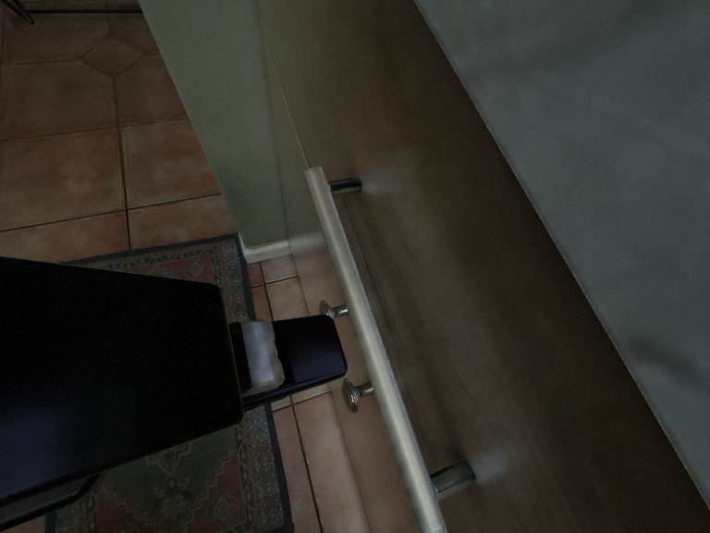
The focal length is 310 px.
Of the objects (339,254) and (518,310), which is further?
(339,254)

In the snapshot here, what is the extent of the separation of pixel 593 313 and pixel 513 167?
0.119 feet

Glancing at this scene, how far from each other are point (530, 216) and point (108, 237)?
1.16 metres

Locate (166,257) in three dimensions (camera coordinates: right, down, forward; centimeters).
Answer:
(-55.8, -2.6, 92.6)

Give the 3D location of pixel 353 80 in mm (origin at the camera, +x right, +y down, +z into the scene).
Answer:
(-1, -96, 161)

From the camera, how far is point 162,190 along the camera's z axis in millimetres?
1012

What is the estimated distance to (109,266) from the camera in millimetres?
893

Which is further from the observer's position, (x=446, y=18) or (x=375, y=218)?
(x=375, y=218)

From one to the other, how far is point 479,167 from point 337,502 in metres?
0.91

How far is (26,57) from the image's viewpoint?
113.0 centimetres

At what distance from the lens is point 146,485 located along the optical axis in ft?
2.37

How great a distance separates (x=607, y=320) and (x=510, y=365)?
0.05m

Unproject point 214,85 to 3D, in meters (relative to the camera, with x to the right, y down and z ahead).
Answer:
(-0.201, -0.260, 0.449)

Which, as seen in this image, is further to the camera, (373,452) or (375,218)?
(373,452)

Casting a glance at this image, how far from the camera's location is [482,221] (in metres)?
0.10

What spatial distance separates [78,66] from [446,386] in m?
1.66

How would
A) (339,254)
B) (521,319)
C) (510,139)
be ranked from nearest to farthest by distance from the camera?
(510,139)
(521,319)
(339,254)

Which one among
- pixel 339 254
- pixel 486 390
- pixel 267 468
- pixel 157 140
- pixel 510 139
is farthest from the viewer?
pixel 157 140

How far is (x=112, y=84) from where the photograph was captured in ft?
3.74

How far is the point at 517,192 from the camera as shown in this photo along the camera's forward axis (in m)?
0.08

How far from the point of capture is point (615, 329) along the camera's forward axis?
5.0 centimetres

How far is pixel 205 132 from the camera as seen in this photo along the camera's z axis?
516 mm

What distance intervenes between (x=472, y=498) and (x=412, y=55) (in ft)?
0.62
